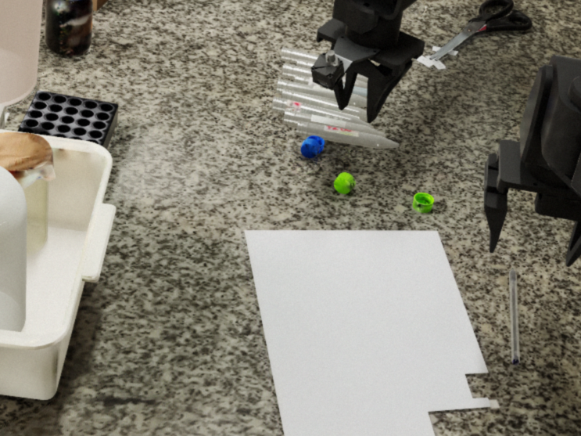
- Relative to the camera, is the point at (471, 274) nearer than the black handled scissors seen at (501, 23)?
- Yep
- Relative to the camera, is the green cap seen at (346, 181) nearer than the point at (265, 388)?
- Nope
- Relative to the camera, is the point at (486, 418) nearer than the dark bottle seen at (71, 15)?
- Yep
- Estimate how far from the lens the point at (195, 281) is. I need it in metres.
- Around 1.35 m
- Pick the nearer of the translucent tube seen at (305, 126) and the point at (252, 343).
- The point at (252, 343)
